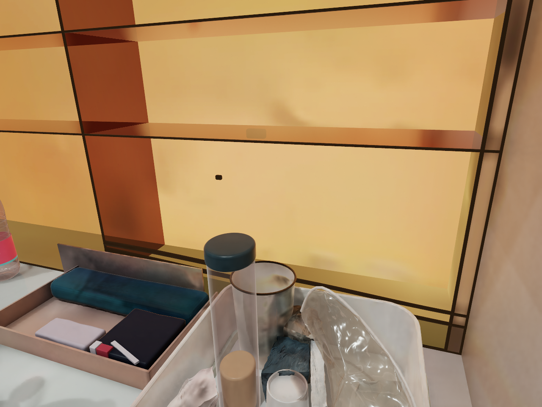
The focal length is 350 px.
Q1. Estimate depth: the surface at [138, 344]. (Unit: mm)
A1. 460

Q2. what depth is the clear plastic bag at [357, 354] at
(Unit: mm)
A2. 324

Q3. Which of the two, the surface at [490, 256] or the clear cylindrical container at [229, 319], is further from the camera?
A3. surface at [490, 256]

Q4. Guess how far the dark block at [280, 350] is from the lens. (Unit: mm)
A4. 404

